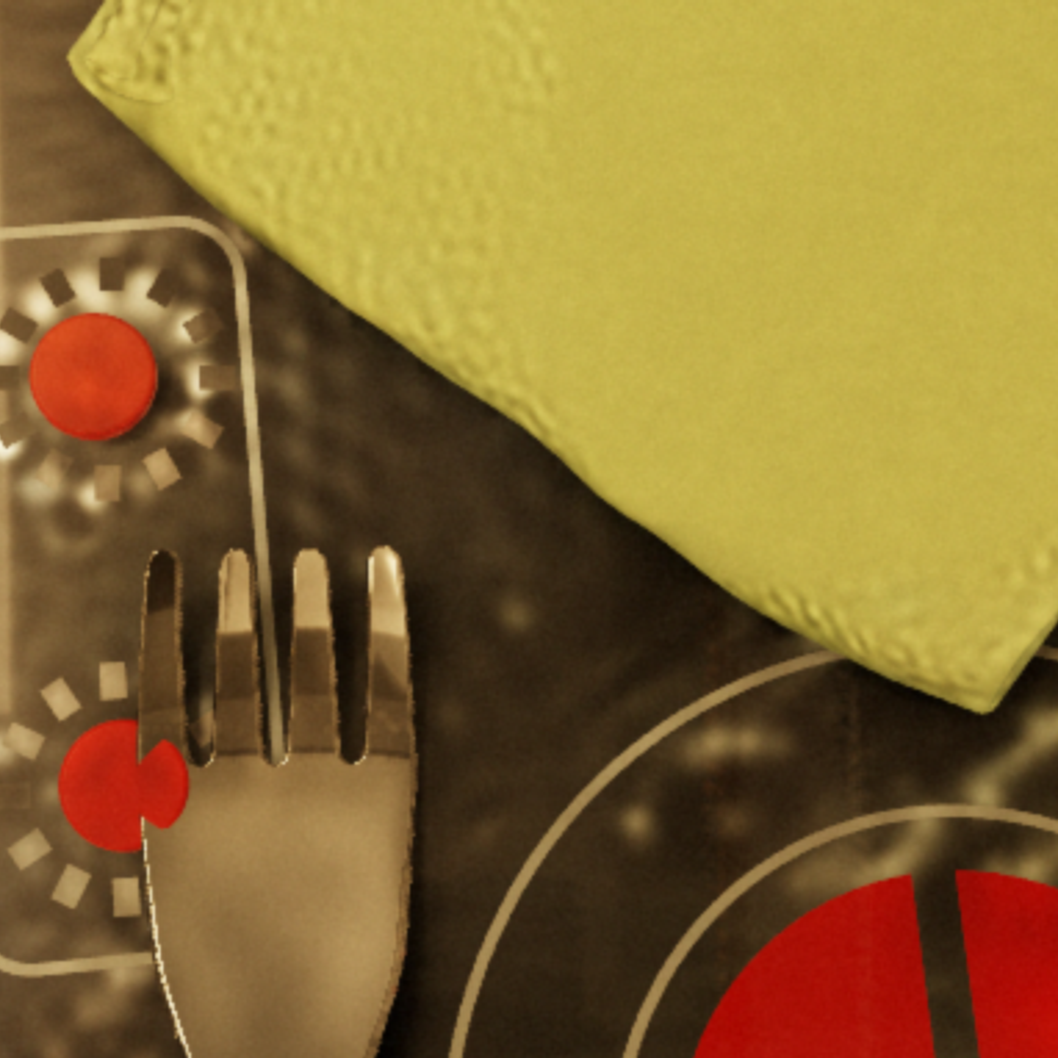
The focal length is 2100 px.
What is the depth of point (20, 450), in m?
0.192
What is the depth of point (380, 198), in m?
0.189
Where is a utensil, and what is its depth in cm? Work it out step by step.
Location: (267, 981)
Edges: (141, 826), (411, 826)
Apparent span = 411 − 141 = 270 px
True span ≈ 2.4 cm
Depth = focal length × true span ÷ apparent span = 2100 × 2.4 ÷ 270 = 18.7 cm
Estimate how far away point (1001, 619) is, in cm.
18.2
